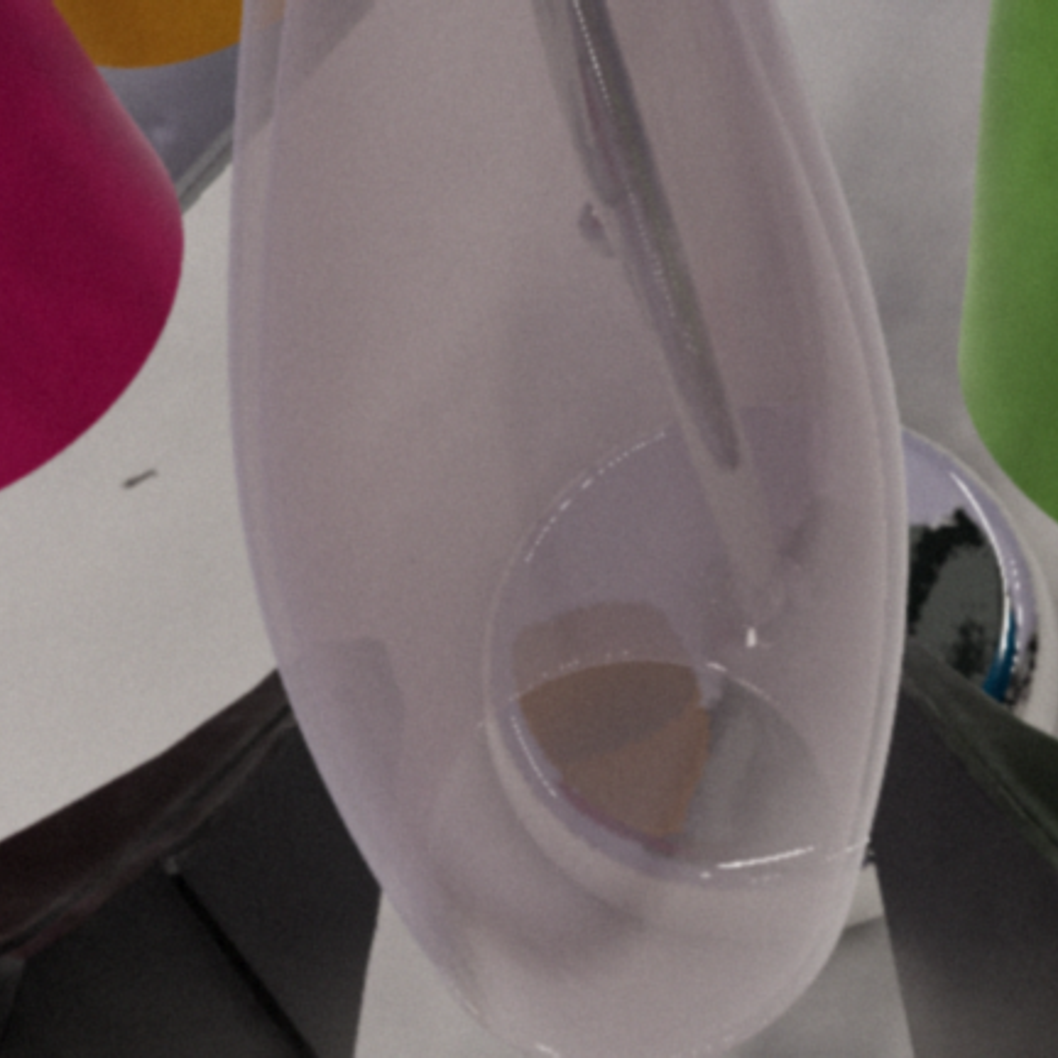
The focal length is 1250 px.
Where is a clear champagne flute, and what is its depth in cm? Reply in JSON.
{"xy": [517, 672], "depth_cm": 7.6}
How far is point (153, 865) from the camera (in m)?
0.09
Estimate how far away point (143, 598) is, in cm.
38.7
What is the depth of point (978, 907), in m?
0.10
